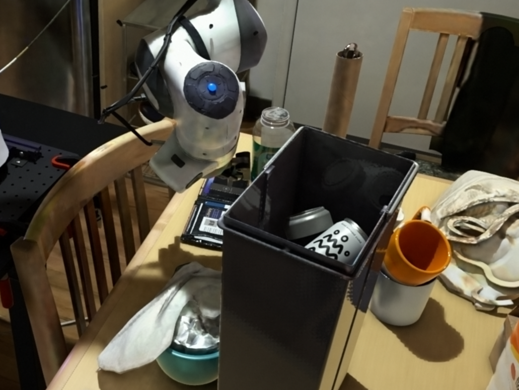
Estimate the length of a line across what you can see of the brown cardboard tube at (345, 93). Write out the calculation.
True size ~ 4.4 cm
Opposite edges: (329, 90), (355, 95)
Apparent size = sqrt((355 - 329)**2 + (95 - 90)**2) = 26 px
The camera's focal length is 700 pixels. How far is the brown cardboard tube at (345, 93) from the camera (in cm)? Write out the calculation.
Depth = focal length * true size / apparent size = 700 * 4.4 / 26 = 118.5 cm
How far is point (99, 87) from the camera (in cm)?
243.7
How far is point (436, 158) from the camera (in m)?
2.041
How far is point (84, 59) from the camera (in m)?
2.249
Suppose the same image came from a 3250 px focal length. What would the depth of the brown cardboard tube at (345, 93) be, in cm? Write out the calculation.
Depth = focal length * true size / apparent size = 3250 * 4.4 / 26 = 550.0 cm
